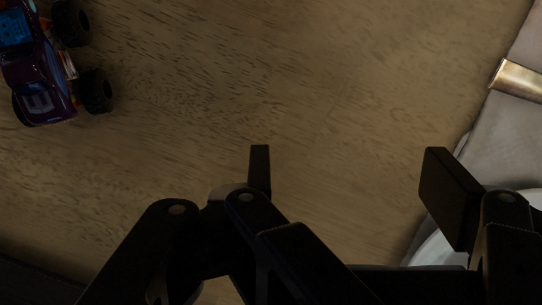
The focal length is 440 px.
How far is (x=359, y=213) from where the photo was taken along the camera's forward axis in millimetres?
314

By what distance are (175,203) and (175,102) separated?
17.4 cm

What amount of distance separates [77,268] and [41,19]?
0.598 ft

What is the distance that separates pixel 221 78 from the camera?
10.88 inches

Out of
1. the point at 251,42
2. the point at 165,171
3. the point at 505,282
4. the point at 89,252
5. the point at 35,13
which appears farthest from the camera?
the point at 89,252

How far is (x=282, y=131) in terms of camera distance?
0.952 feet

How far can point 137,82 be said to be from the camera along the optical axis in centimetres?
27.7

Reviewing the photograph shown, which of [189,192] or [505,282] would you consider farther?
[189,192]

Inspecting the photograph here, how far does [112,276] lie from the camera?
91 mm

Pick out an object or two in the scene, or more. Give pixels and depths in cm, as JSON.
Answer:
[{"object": "toy truck", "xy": [24, 47], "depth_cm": 22.6}]

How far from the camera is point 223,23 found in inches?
10.39

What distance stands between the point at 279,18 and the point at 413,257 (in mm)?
181

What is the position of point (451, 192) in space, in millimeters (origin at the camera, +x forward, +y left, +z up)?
(142, -58, -13)

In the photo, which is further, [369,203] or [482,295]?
[369,203]

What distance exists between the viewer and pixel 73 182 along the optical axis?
30.2 centimetres

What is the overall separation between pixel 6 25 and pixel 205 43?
4.08 inches

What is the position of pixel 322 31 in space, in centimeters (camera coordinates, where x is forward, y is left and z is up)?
(26.7, -3.1, 7.3)

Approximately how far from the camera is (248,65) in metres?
0.274
